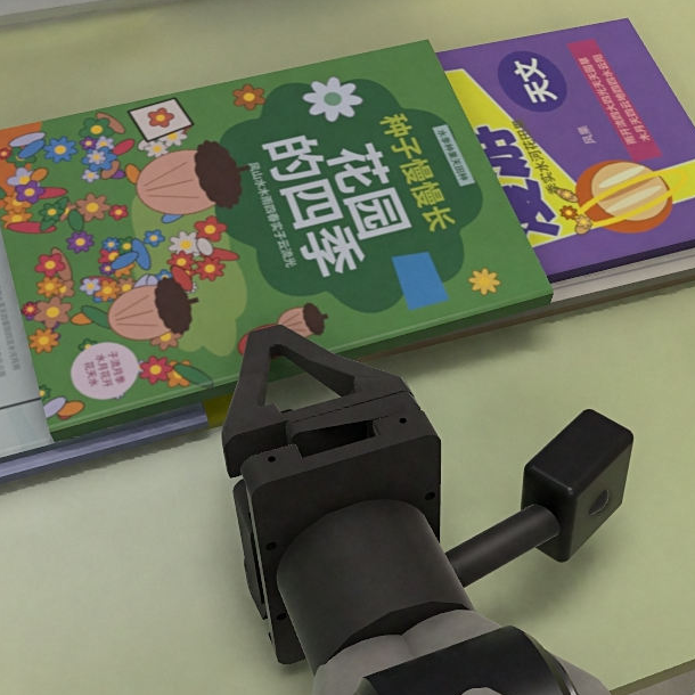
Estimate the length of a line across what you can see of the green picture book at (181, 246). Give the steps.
True size ≈ 21.5 cm
Opposite edges: (14, 288), (493, 169)
Size in the image = √((493 − 14)² + (288 − 169)²) = 494 px
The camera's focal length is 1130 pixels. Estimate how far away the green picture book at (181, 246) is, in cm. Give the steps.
Distance = focal length × true size / size in the image = 1130 × 21.5 / 494 = 49.2 cm
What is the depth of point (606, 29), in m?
0.594
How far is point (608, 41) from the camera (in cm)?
59.0
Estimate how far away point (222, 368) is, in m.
0.457
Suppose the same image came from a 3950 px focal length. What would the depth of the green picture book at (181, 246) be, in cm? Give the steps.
Distance = focal length × true size / size in the image = 3950 × 21.5 / 494 = 171.9 cm
